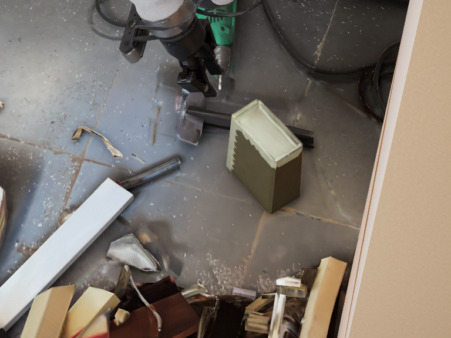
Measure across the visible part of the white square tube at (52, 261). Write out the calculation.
Real size ~ 6.0 cm
Opposite edges: (38, 248), (63, 272)
Size in pixels = sqrt((63 - 38)**2 + (272 - 248)**2) = 35 px
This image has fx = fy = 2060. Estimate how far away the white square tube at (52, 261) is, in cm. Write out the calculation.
Distance = focal length * real size / size in pixels = 2060 * 6.0 / 35 = 353.1 cm
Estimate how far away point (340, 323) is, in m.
3.373
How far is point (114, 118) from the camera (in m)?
3.706
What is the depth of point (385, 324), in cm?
245.7
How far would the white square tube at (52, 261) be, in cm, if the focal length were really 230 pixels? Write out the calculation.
Distance = focal length * real size / size in pixels = 230 * 6.0 / 35 = 39.4 cm
